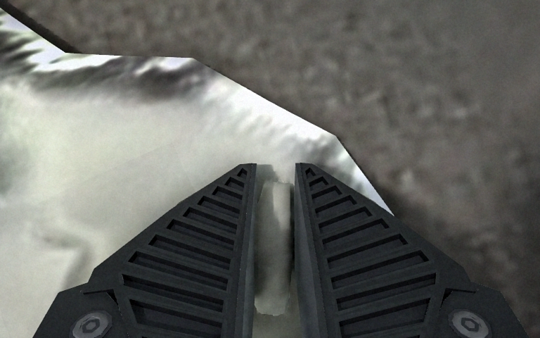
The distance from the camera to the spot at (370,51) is 11.6 centimeters.
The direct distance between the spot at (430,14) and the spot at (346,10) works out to 2.6 centimeters.
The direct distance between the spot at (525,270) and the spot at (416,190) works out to 4.1 centimeters.
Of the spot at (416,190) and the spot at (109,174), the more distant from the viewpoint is the spot at (416,190).
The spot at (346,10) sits 11.7 centimeters from the camera.
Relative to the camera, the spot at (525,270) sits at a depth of 11.3 centimeters.
